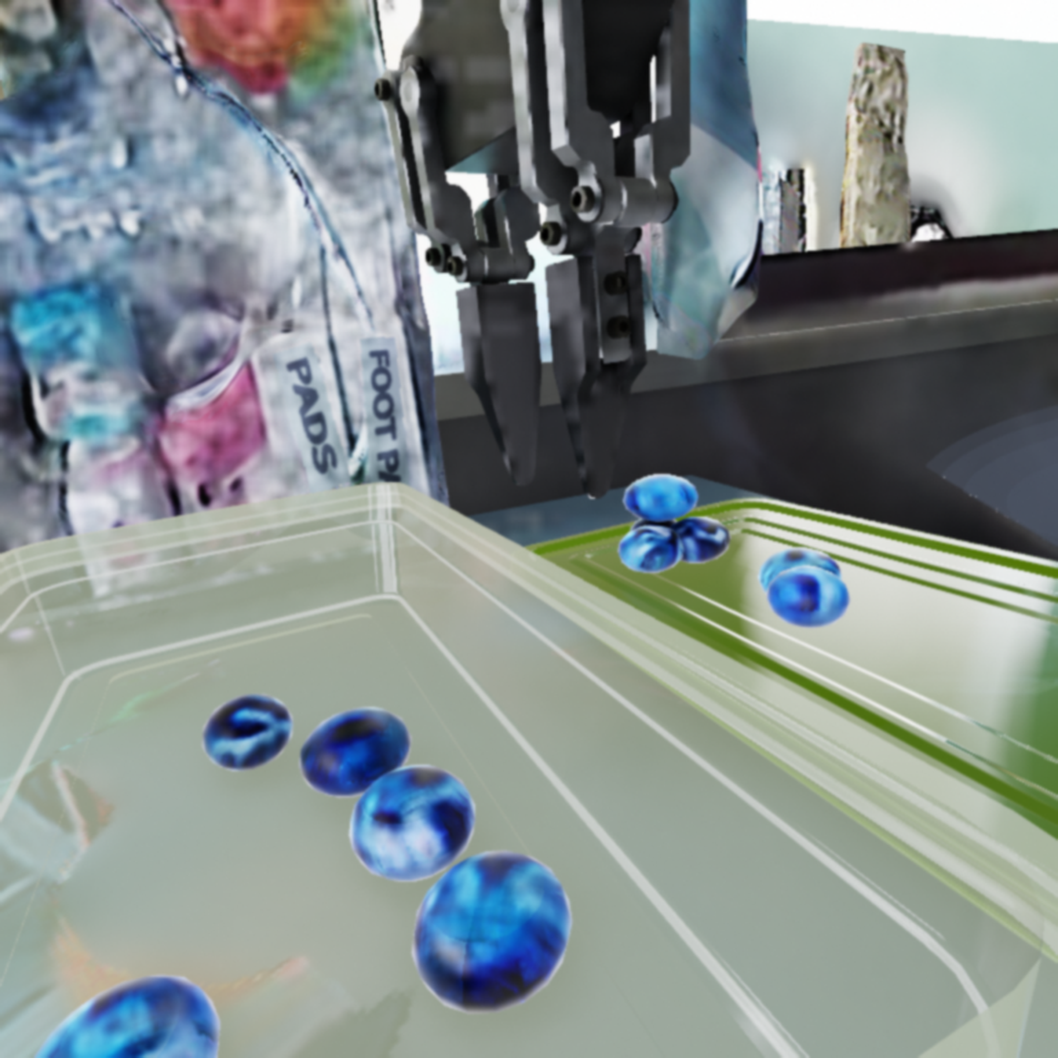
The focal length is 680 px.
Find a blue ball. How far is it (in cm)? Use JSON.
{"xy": [263, 722], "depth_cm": 19.0}
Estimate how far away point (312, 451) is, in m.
0.344
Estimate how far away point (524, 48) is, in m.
0.142
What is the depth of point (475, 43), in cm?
16.4
